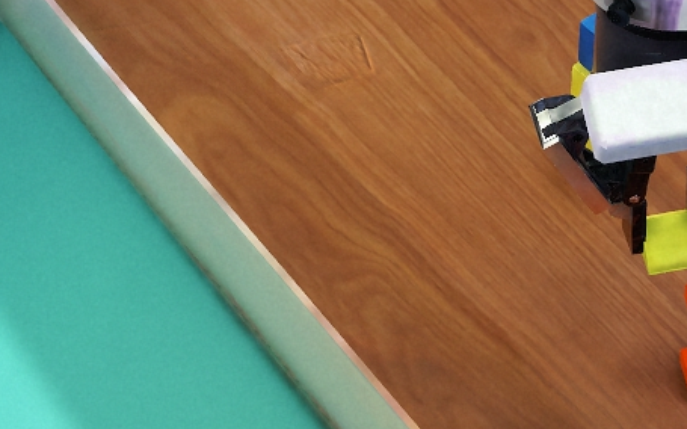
Could you estimate how far the yellow triangular block seen at (665, 234) is from the camera? Reply in plain English.
=> Its depth is about 1.87 m.
how far away is the surface at (32, 20) from the yellow triangular block seen at (665, 234)
Reply in plain English.
=> Estimated: 0.36 m.
How far does the surface at (32, 20) lie from the point of view of this shot? Reply in plain English.
=> Approximately 1.98 m.
distance camera the surface at (27, 2)
Reply in plain English.
=> 1.96 m.
Depth reading at the surface at (286, 302)? Reply in plain English.
=> Close to 1.80 m.
Now determine: the surface at (656, 40) or the surface at (77, 112), which is farther from the camera? Reply in plain English.
=> The surface at (77, 112) lies farther out.
